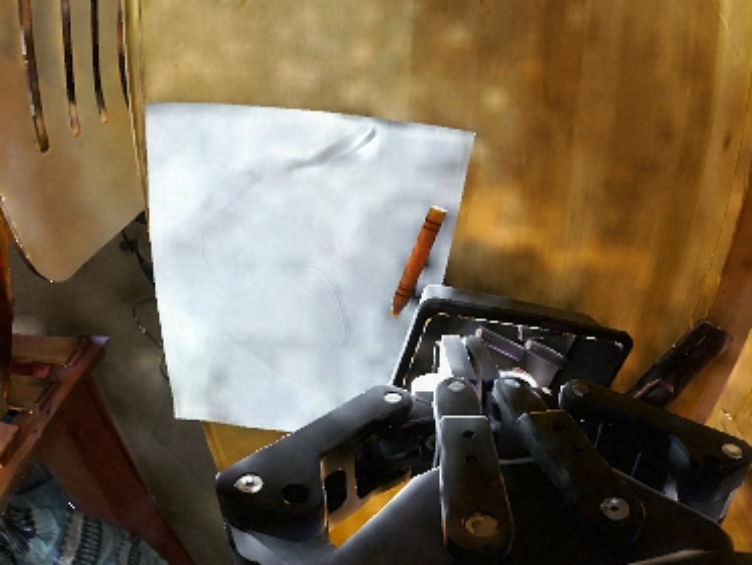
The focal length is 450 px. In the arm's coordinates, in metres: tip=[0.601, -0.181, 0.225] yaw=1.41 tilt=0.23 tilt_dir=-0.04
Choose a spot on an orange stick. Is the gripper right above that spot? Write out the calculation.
Orange stick: at (420, 257)
Where the gripper would land: (420, 219)
Offset right in the image ≈ 0.001 m
Offset up in the image ≈ -0.025 m
Image right, in the arm's axes = (cos(yaw), sin(yaw)) = (cos(1.41), sin(1.41)) = (0.160, 0.987)
Image up, in the arm's axes = (-sin(yaw), cos(yaw)) = (-0.987, 0.160)
Move = offset right × image right + offset up × image up = 0.001 × (0.160, 0.987) + (-0.025) × (-0.987, 0.160) = (0.025, -0.003) m
Target = tip + move = (0.601, -0.181) + (0.025, -0.003) = (0.626, -0.184) m
Length of the move = √(0.025² + (-0.003)²) = 0.025 m
Lined up (within 0.02 m)? 0.025 ≥ 0.02, so no
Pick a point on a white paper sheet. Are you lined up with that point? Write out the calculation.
White paper sheet: at (234, 255)
Where the gripper would land: (420, 219)
Offset right in the image ≈ -0.131 m
Offset up in the image ≈ -0.025 m
Image right, in the arm's axes = (cos(yaw), sin(yaw)) = (cos(1.41), sin(1.41)) = (0.160, 0.987)
Image up, in the arm's axes = (-sin(yaw), cos(yaw)) = (-0.987, 0.160)
Move = offset right × image right + offset up × image up = -0.131 × (0.160, 0.987) + (-0.025) × (-0.987, 0.160) = (0.004, -0.133) m
Target = tip + move = (0.601, -0.181) + (0.004, -0.133) = (0.605, -0.314) m
Length of the move = √(0.004² + (-0.133)²) = 0.133 m
Lined up (within 0.02 m)? 0.133 ≥ 0.02, so no
